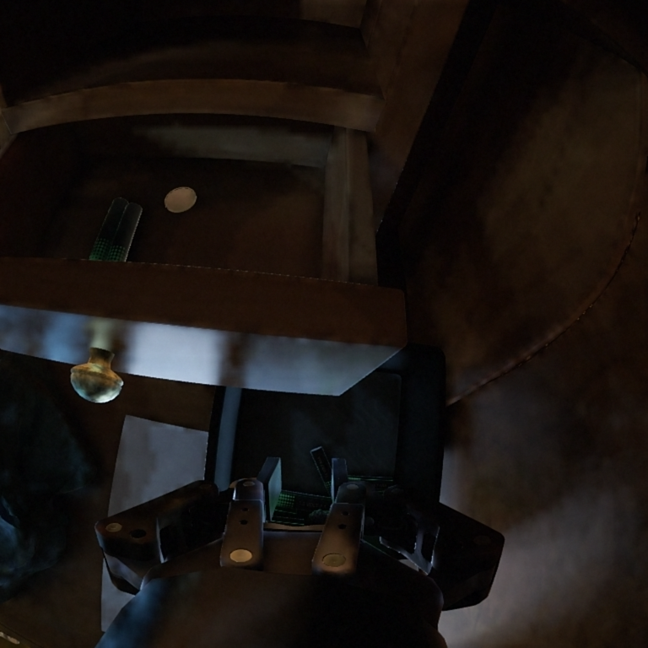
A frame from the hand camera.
Distance of the beige oval disc at pixel (184, 202) from the lens? Approximately 16.8 cm.
Distance of the battery at pixel (317, 454) from the lens? Approximately 25.1 cm.
Distance of pixel (141, 255) from the lens? Approximately 15.4 cm.
Distance of pixel (236, 62) from the lens? Approximately 11.1 cm.
Distance of pixel (413, 60) from the lens? Approximately 9.1 cm.
Distance of pixel (278, 82) from the lens? Approximately 10.2 cm.
I'd like the distance from the camera to pixel (309, 29). It's about 16.4 cm away.
